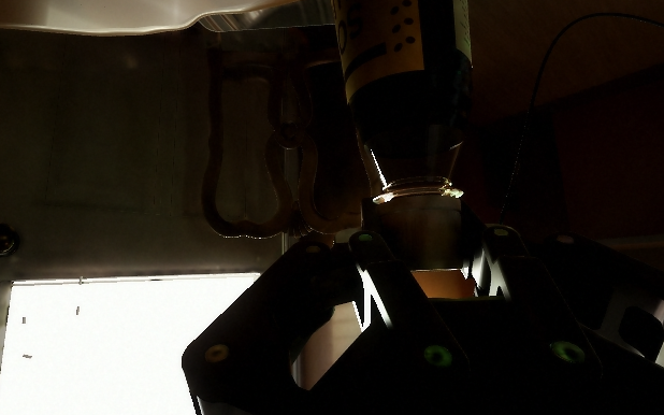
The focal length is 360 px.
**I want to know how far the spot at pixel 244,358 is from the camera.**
The camera is separated from the spot at pixel 244,358 by 79 mm.

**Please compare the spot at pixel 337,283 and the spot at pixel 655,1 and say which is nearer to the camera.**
Of the spot at pixel 337,283 and the spot at pixel 655,1, the shallower in depth is the spot at pixel 337,283.

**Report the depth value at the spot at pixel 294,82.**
In this image, the depth of the spot at pixel 294,82 is roughly 899 mm.

